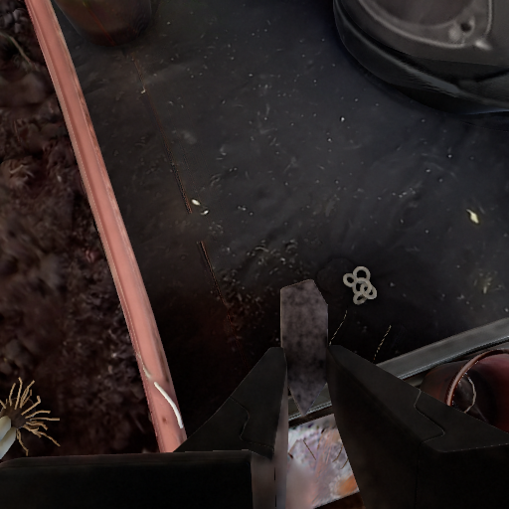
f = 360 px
required lateral move for the green onion seedling at (15, 410): Left
distance from camera to the green onion seedling at (15, 410): 22.7 cm
